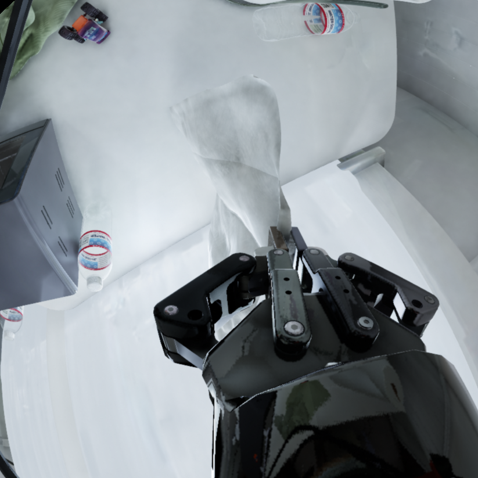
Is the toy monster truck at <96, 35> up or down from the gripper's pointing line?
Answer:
up
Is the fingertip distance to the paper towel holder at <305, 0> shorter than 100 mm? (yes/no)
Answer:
no
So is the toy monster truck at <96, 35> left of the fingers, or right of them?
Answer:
left
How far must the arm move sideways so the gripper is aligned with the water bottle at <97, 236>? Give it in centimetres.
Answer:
left: 27.9 cm
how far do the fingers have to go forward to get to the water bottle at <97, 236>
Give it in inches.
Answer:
7.3 in
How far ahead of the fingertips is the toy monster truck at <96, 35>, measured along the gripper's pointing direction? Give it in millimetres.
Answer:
140 mm
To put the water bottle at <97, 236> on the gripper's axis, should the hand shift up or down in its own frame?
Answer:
down
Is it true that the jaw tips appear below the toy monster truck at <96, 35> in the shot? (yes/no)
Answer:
yes
